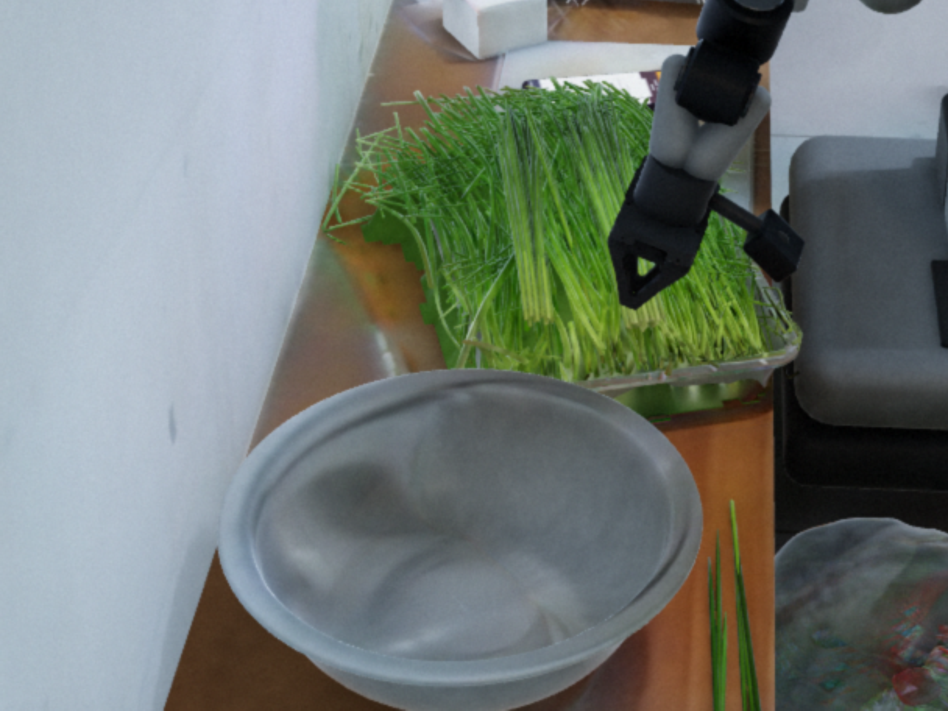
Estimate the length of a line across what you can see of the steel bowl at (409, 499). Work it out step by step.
True span ≈ 34.0 cm
Edges: (217, 539), (701, 539)
Span in pixels = 701 − 217 = 484 px
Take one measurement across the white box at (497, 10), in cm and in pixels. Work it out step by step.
True span ≈ 12.0 cm
Edges: (442, 10), (547, 10)
Span in pixels = 547 − 442 = 105 px
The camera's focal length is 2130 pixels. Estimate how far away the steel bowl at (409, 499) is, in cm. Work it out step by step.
Depth = focal length × true span ÷ span in pixels = 2130 × 34.0 ÷ 484 = 149.6 cm
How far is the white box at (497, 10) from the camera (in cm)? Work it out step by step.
Depth = focal length × true span ÷ span in pixels = 2130 × 12.0 ÷ 105 = 243.4 cm
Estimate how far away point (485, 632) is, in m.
1.552
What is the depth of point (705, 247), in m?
1.884
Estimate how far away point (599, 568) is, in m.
1.607
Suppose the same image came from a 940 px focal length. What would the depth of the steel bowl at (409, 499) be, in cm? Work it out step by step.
Depth = focal length × true span ÷ span in pixels = 940 × 34.0 ÷ 484 = 66.0 cm
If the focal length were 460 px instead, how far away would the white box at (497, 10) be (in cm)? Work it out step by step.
Depth = focal length × true span ÷ span in pixels = 460 × 12.0 ÷ 105 = 52.6 cm
